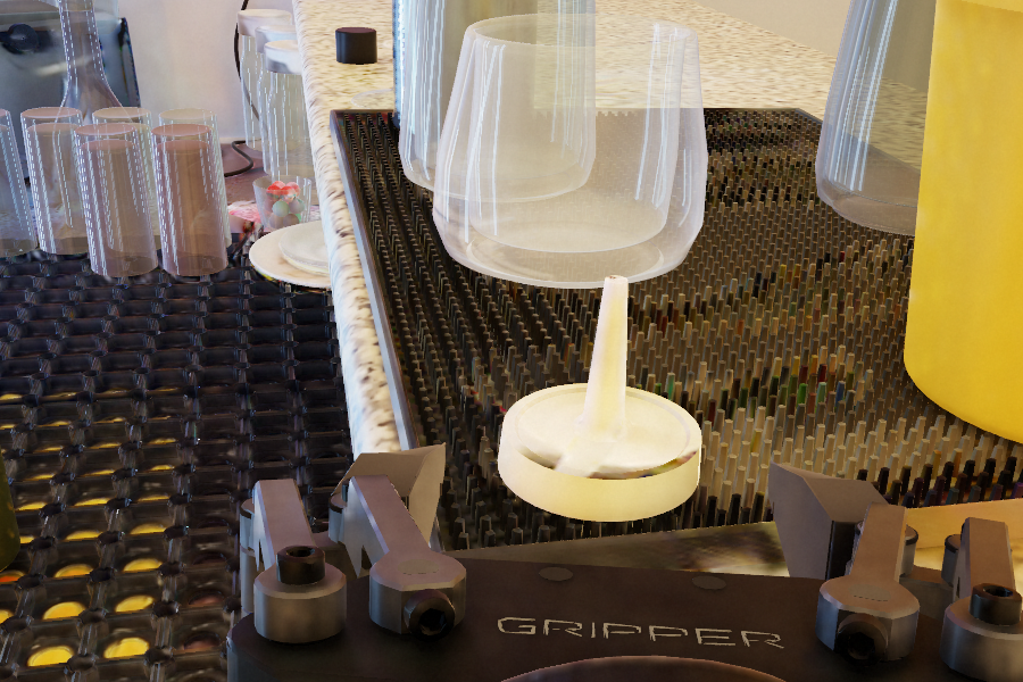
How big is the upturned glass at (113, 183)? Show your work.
Actual size ≈ 14.9 cm
Edges: (106, 123), (126, 276)
Size in the image = sqrt((126 - 106)^2 + (276 - 123)^2) = 154 px
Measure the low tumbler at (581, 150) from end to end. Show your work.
Actual size ≈ 9.5 cm
Edges: (440, 141), (708, 159)
Size in the image = sqrt((708 - 440)^2 + (159 - 141)^2) = 269 px
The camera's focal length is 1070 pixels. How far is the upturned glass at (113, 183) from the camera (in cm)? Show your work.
Distance = focal length * actual size / size in the image = 1070 * 14.9 / 154 = 103.5 cm
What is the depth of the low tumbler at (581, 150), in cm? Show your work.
Distance = focal length * actual size / size in the image = 1070 * 9.5 / 269 = 37.8 cm
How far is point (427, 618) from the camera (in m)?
0.118
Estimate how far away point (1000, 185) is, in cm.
27.1
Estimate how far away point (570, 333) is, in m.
0.370
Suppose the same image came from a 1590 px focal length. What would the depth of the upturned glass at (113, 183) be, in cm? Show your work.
Distance = focal length * actual size / size in the image = 1590 * 14.9 / 154 = 153.8 cm
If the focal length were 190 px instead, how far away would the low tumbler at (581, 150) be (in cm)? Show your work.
Distance = focal length * actual size / size in the image = 190 * 9.5 / 269 = 6.7 cm
